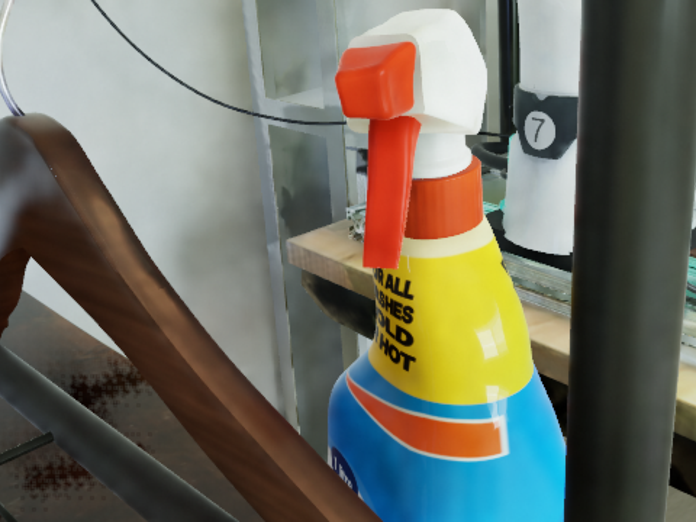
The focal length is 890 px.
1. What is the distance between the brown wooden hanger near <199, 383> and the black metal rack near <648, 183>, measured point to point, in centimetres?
roughly 15.6 centimeters
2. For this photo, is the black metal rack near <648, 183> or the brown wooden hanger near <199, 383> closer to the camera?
It looks like the black metal rack is nearer.
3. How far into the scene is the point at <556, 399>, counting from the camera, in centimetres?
Looks like 77.2 centimeters.
